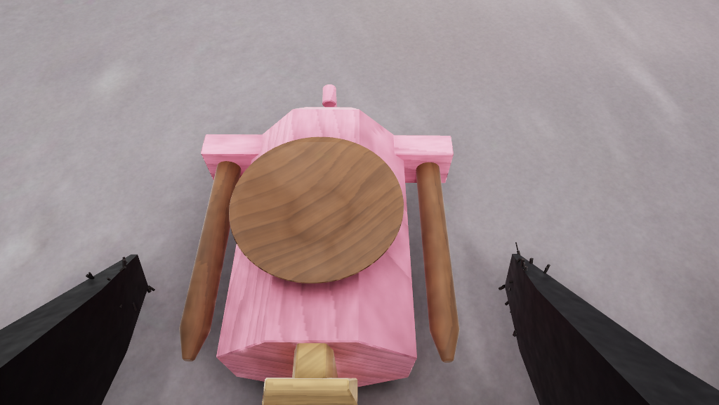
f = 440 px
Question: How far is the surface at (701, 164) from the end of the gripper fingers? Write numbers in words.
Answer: sixteen centimetres

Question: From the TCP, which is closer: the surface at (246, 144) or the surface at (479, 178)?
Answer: the surface at (246, 144)

